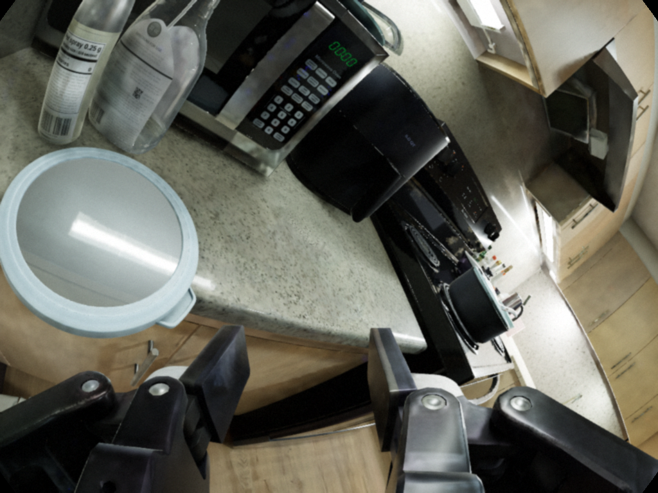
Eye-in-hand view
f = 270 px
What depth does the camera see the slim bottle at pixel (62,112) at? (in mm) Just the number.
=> 142
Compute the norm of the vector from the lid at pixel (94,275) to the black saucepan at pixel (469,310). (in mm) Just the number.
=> 638
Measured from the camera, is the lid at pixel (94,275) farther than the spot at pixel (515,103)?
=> no
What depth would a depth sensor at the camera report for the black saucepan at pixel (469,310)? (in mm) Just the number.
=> 548
